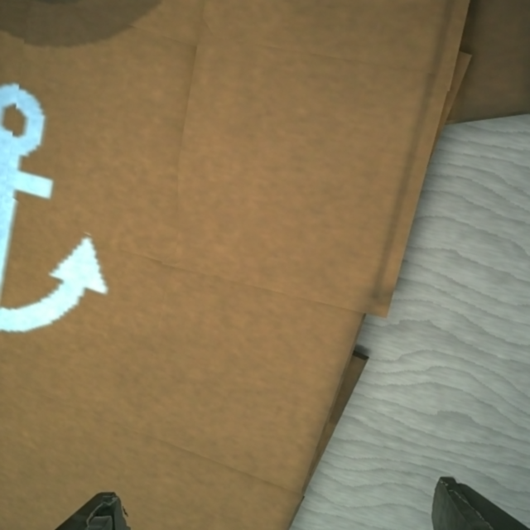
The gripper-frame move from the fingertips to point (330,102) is 18 mm to the right, 56 mm up and 110 mm forward.
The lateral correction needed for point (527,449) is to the right.
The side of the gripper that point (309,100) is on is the right.
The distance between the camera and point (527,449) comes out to 199 mm.
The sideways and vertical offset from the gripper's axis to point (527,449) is 90 mm to the right and 60 mm down.
